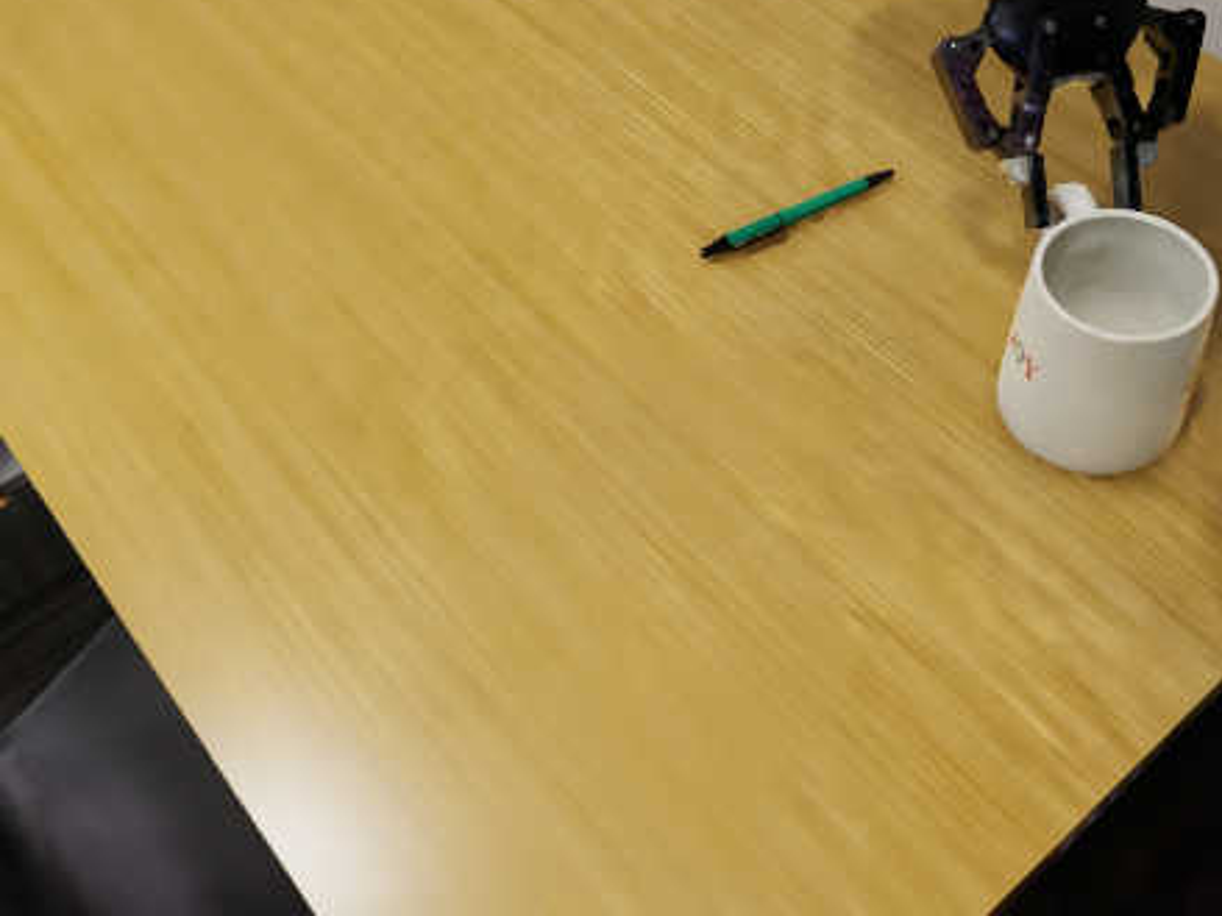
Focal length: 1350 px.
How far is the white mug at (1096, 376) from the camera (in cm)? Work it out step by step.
Real size ≈ 13.6 cm
Edge pixels: (1071, 470), (1142, 212)
Size in pixels = √((1142 - 1071)² + (470 - 212)²) = 268 px
Depth = focal length · real size / size in pixels = 1350 · 13.6 / 268 = 68.5 cm
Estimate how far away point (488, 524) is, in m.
0.701
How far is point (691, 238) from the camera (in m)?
0.827
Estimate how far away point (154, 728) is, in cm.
100.8
